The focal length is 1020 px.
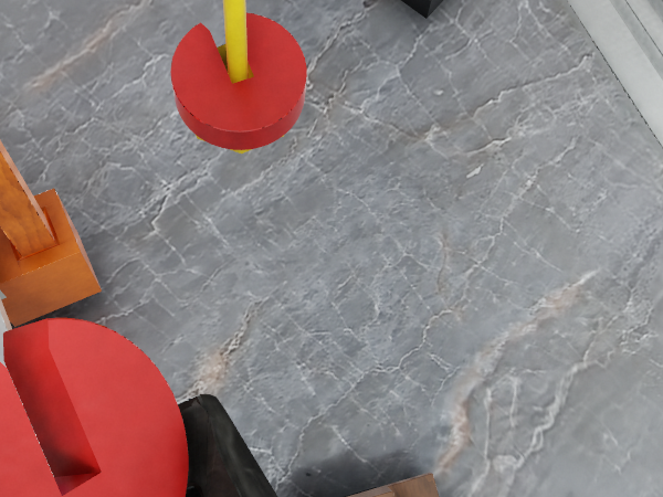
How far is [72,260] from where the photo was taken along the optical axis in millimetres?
406

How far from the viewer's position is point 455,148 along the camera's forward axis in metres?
0.499

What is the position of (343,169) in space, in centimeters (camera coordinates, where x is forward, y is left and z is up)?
(49.2, -0.6, 3.8)

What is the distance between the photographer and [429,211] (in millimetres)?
487

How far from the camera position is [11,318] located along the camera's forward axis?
0.433 metres

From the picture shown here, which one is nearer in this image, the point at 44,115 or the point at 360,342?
the point at 360,342

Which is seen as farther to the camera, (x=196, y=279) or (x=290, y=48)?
(x=196, y=279)

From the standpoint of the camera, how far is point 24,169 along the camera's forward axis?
0.484m

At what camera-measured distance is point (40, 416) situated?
16.3 cm

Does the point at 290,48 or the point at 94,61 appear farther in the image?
the point at 94,61

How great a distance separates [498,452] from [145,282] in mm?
178

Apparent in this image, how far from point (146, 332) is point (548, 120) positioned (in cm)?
22.3

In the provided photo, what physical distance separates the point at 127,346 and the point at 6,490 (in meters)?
0.030

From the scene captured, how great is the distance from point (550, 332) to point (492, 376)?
3.5 centimetres

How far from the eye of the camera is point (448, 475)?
0.445m

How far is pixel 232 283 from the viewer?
470mm

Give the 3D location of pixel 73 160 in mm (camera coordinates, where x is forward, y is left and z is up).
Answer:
(487, 123, 42)
